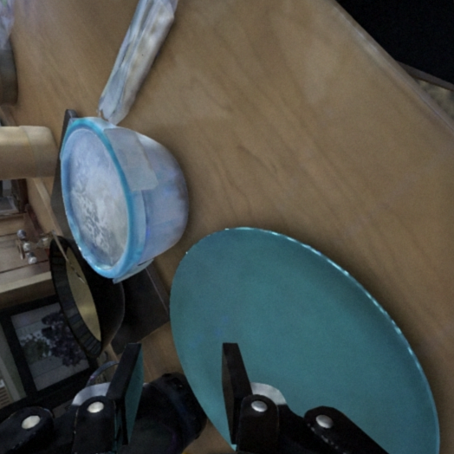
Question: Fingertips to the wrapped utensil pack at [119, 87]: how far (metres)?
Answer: 0.327m

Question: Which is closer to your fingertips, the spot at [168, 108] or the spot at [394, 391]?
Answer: The spot at [394, 391]

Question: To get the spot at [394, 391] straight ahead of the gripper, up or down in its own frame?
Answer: Down

